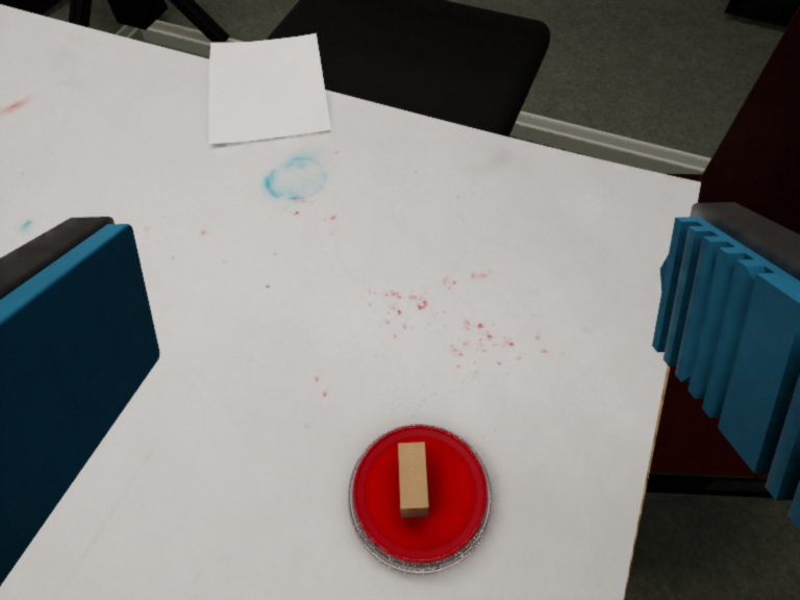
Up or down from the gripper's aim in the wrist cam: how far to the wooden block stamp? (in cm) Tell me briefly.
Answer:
Roughly 18.9 cm down.
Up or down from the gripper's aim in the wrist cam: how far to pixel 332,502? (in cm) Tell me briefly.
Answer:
Roughly 21.7 cm down.
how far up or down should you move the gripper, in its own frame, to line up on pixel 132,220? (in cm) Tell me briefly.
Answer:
Move 10.4 cm down.
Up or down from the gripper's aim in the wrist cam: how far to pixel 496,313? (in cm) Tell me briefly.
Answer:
Roughly 14.7 cm down.
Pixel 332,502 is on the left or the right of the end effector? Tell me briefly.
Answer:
From what I can see, left.
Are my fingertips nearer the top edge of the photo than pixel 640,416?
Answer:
Yes.
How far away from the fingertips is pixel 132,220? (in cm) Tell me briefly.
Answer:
43.3 cm in a straight line.
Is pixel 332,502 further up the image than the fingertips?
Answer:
No.
